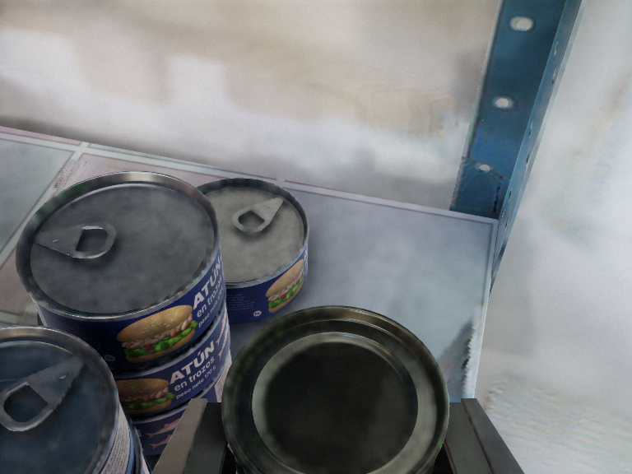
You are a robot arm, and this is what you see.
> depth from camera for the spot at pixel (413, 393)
181 millimeters
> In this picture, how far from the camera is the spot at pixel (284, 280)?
417 millimeters
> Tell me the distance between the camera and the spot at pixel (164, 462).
163 millimeters
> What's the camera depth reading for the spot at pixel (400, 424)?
176 millimeters
